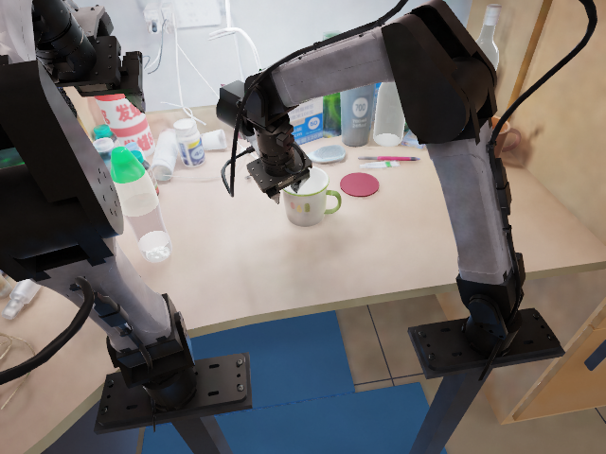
front-most of the surface at (x=118, y=302), the surface at (x=320, y=314)	The surface at (x=118, y=302)
estimated depth of the red coaster @ (x=366, y=181)	89.0 cm
depth reading for the pill bottle @ (x=189, y=152)	93.4 cm
direct distance the red coaster @ (x=366, y=181)–the pill bottle @ (x=189, y=152)	43.1 cm
more distant: the surface at (x=37, y=132) or the surface at (x=397, y=428)	The surface at (x=397, y=428)
